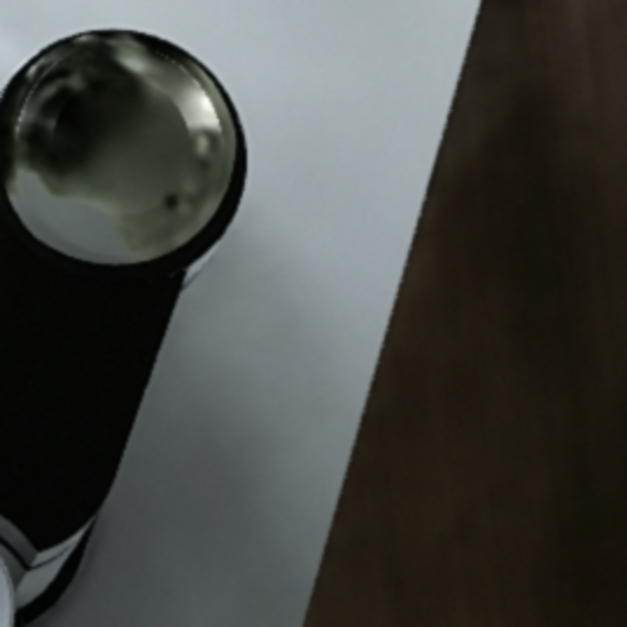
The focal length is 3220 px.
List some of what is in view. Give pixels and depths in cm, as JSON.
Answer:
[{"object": "black coffee machine", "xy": [66, 171], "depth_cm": 169.3}]

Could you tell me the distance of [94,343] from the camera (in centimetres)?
169.4

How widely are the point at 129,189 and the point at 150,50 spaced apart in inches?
3.11

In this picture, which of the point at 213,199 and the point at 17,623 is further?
the point at 17,623

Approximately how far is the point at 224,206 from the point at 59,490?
177 millimetres

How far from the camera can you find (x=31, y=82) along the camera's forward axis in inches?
67.10

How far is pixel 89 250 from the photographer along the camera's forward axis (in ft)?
5.568

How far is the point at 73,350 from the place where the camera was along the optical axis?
1.692 m

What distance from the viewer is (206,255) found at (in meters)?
1.725

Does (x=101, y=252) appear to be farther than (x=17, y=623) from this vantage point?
No

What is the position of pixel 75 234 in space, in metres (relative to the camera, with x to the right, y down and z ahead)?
(-0.125, -0.042, 1.695)

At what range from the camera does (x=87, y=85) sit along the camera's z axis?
170.1 cm

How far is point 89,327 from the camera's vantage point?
5.563 feet

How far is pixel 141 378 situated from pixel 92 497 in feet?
0.225

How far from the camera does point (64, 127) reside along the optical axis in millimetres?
1695

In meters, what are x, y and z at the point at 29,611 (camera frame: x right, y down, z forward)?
(-0.172, 0.180, 1.940)

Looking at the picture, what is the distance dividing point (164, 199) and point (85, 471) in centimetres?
15.0
